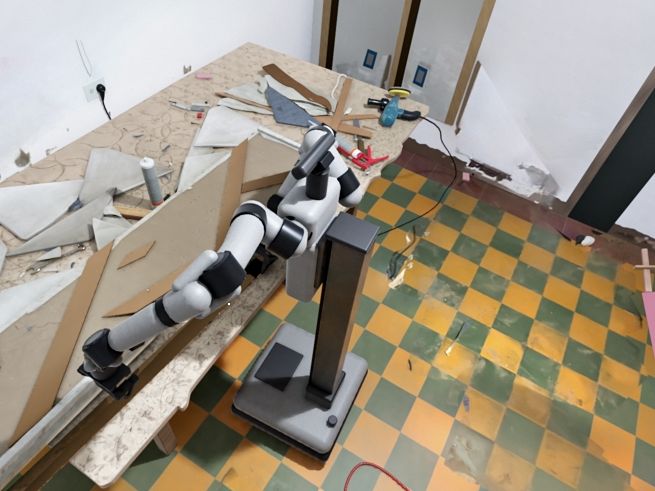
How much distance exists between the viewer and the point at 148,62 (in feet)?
7.255

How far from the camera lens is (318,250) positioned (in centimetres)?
131.7

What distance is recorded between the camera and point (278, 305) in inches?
100.38

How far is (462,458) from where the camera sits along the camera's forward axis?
6.865ft

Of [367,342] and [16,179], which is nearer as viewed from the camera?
[16,179]

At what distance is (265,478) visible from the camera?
196.1 cm

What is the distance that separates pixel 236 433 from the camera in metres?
2.075

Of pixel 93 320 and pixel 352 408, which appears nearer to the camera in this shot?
pixel 93 320

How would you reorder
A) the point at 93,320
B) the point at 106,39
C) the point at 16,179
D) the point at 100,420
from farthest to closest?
the point at 106,39, the point at 16,179, the point at 93,320, the point at 100,420

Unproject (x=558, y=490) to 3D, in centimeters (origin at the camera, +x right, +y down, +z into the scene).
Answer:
(102.5, 108.9, 203.7)

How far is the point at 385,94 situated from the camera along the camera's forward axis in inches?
98.84

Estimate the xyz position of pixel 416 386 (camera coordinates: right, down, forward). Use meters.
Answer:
(0.446, 0.711, 2.302)

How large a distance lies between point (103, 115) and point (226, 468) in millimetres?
1682

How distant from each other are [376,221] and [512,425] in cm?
145.0

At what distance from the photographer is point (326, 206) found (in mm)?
1251

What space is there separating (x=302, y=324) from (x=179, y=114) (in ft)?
4.064

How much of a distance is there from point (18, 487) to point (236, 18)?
243.0 centimetres
